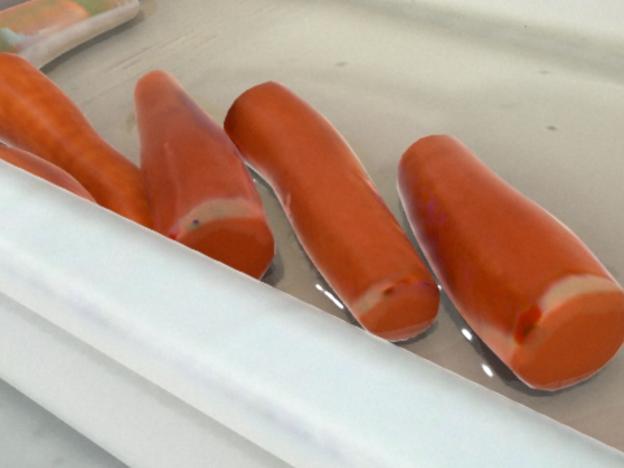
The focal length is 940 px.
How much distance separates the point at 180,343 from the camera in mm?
109

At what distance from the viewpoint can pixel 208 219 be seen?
23.4cm

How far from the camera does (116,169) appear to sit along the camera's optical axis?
27.4 cm

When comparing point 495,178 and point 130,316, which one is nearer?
point 130,316

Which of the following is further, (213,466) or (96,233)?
(213,466)

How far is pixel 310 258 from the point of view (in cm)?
25.3

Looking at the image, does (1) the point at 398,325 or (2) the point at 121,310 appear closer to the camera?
(2) the point at 121,310

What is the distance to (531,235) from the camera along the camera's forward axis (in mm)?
213

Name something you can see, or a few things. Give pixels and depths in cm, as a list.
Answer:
- blunt orange carrot (538,308): 20.0 cm

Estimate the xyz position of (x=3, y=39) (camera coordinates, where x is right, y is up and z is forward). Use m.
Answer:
(-0.116, 0.073, 0.350)

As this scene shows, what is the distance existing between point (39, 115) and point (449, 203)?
140mm

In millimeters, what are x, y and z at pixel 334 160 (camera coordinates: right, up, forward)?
(6, 20, 260)

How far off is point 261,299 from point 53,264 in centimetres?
3.0

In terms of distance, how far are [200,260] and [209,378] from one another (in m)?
0.020

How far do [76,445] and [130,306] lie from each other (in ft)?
0.390

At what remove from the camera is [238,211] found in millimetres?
235

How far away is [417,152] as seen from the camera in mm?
262

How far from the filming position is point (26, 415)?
0.755 feet
